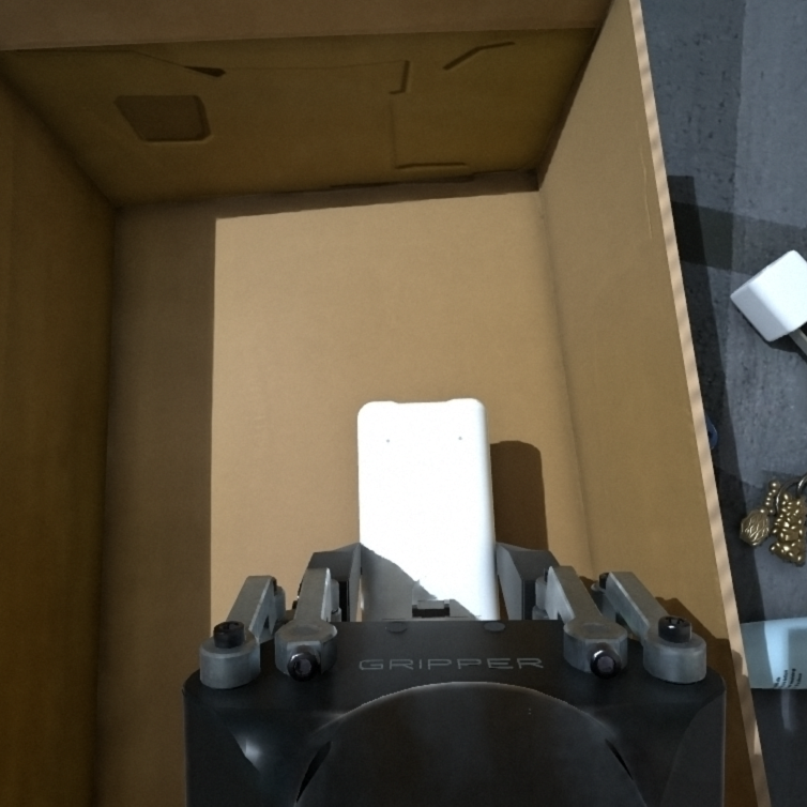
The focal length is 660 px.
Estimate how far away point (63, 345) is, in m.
0.249
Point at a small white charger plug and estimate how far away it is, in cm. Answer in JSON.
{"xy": [774, 299], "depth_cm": 27.9}
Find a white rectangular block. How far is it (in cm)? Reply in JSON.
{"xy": [431, 456], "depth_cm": 22.4}
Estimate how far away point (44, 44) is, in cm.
21.5
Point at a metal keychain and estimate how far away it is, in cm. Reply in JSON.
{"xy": [787, 524], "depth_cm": 27.6}
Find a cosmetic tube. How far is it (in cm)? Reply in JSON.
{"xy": [805, 660], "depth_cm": 24.9}
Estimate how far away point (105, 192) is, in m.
0.298
